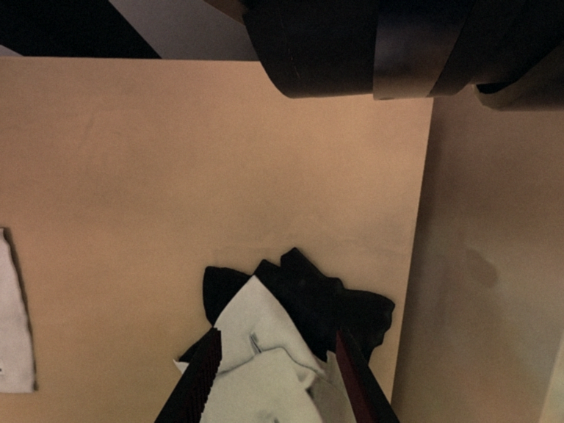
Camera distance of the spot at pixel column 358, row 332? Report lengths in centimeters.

27.6 cm

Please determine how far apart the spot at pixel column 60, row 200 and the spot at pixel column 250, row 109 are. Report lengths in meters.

0.328 m

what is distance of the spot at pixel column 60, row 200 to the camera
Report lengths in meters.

0.283 m

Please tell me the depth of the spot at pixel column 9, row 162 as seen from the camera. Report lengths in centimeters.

27.4 cm

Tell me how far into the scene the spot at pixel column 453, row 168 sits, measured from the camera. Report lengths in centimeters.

36.5 cm

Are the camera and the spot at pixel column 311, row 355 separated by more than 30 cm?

nope

